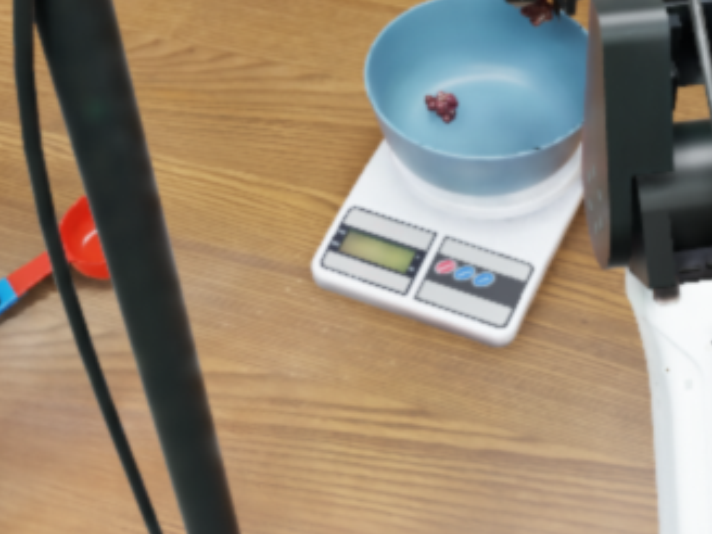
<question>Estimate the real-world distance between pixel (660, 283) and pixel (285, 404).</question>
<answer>About 16.8 inches apart.</answer>
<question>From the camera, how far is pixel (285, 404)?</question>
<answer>41.4 inches.</answer>
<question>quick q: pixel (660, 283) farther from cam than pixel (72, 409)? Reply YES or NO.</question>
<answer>NO</answer>
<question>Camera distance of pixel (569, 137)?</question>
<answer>The camera is 41.5 inches from pixel (569, 137).</answer>
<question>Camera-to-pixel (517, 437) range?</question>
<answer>Maybe 40.4 inches.</answer>
